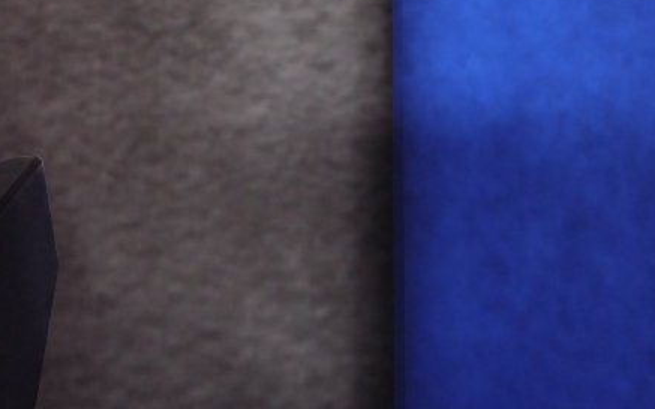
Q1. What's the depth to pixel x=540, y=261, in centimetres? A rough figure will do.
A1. 12 cm

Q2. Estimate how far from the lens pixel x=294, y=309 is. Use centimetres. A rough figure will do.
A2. 12 cm

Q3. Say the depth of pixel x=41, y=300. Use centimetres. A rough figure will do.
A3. 9 cm

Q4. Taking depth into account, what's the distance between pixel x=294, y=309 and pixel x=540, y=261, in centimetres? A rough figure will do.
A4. 3 cm

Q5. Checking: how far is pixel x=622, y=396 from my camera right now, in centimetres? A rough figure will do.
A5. 11 cm

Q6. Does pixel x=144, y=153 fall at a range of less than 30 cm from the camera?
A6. Yes

